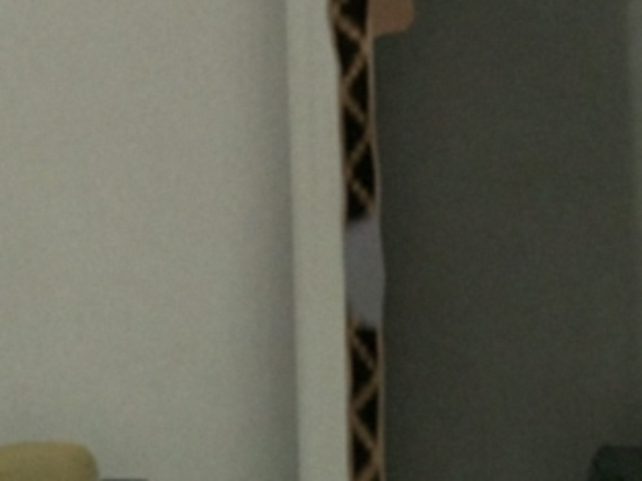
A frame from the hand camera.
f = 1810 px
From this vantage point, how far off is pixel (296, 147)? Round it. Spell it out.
ten centimetres
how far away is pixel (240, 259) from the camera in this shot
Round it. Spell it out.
eleven centimetres
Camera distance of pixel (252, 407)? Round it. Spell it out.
eleven centimetres
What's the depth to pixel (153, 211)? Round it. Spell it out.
eleven centimetres
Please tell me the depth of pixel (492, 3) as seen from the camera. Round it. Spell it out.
eleven centimetres
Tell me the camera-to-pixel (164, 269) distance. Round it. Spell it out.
eleven centimetres
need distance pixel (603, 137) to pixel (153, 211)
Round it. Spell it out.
three centimetres
